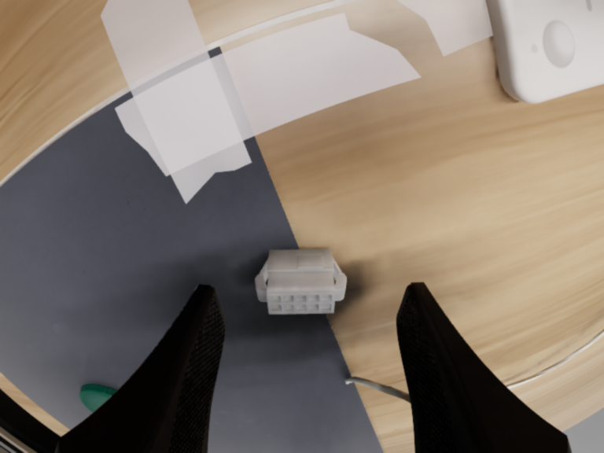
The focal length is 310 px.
Question: depth of pixel 601,366
Answer: About 20.5 centimeters.

Question: How far away from the viewer does pixel 49,197 sit?
Answer: About 10.8 centimeters.

Question: Depth comparison between pixel 255,427 and pixel 564,110: which is farther?
Answer: Pixel 255,427.

